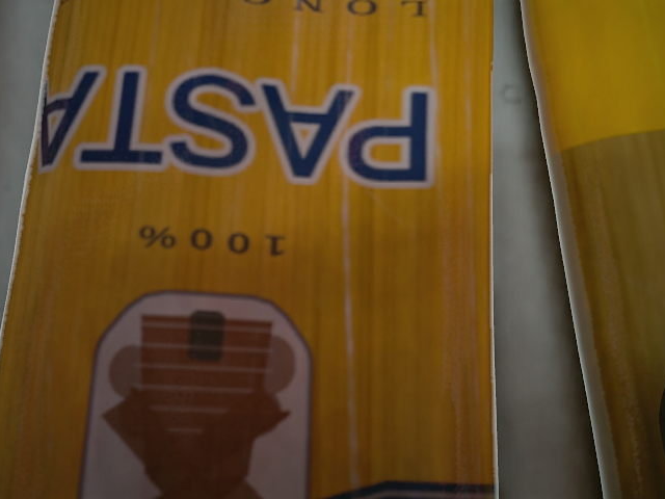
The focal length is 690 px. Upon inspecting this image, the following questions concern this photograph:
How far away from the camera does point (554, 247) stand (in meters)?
0.138

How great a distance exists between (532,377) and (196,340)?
0.213ft

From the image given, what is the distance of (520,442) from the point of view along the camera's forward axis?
12.8 centimetres

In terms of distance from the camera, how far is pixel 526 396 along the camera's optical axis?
0.427 ft

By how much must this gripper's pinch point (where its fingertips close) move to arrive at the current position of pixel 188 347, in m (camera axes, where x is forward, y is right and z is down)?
(0.025, -0.010, -0.001)

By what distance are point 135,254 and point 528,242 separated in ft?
0.249

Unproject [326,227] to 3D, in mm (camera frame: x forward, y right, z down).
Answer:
(111, -1, -4)

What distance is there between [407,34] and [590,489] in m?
0.087

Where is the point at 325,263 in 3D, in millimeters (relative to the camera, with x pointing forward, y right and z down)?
(110, -1, 2)

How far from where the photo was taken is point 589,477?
0.416 ft

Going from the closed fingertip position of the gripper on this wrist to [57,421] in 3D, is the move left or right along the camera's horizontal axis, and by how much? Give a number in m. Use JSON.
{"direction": "left", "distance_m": 0.029}

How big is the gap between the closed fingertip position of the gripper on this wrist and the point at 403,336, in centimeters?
3.7

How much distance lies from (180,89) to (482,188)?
0.173 feet

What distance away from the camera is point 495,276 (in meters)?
0.136

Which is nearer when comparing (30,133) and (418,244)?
(418,244)

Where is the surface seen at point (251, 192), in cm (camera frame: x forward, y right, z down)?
(11.0, -1.3, -0.9)

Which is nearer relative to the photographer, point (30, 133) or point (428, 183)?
point (428, 183)

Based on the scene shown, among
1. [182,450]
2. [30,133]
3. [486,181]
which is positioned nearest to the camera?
[182,450]

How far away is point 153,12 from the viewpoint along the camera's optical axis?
11.7 centimetres

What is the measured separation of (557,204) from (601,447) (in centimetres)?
4.4

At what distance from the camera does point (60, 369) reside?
101 mm

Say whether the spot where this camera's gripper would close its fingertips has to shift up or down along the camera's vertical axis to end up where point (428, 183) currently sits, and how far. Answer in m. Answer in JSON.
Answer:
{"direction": "up", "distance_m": 0.026}

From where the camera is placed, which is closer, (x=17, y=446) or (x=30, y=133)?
(x=17, y=446)

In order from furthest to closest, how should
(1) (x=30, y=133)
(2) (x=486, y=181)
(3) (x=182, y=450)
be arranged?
(1) (x=30, y=133)
(2) (x=486, y=181)
(3) (x=182, y=450)

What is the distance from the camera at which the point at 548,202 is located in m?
0.140

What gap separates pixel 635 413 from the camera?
11.5 centimetres

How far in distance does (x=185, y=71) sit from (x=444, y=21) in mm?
46
